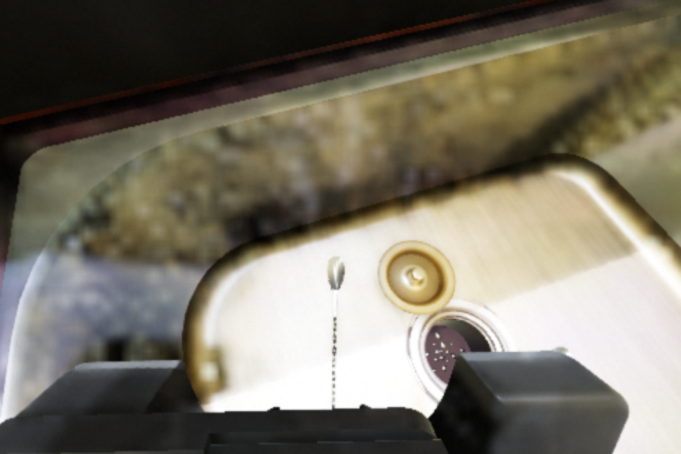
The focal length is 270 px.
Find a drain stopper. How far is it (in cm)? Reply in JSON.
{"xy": [411, 282], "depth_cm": 29.5}
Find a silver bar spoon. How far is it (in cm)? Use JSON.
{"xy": [335, 269], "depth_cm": 30.6}
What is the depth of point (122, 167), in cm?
16.3
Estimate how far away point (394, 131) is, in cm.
22.3
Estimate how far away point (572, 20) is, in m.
0.210
